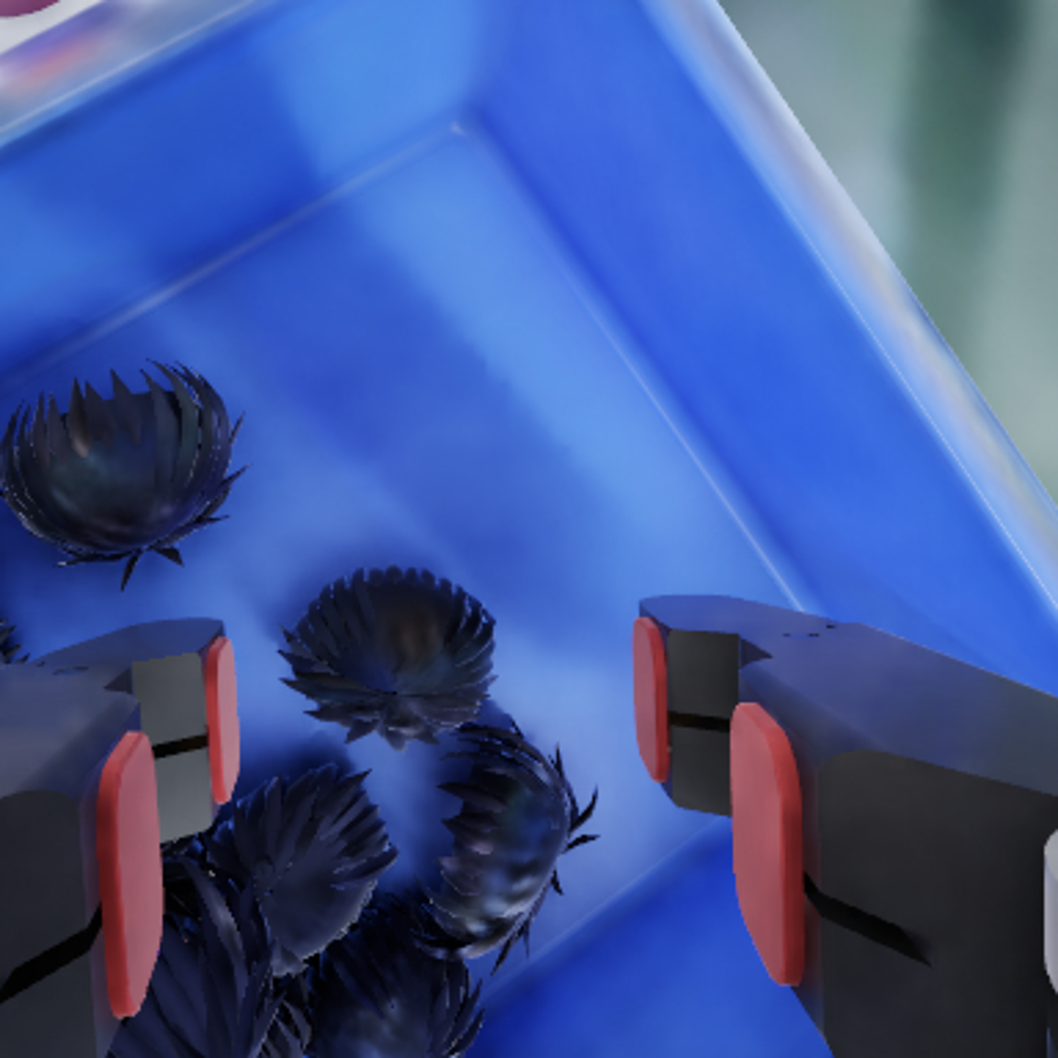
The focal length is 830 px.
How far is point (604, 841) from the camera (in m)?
0.264
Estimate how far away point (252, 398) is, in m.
0.256
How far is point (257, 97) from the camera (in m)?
0.199
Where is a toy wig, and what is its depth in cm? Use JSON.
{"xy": [428, 632], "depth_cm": 21.9}
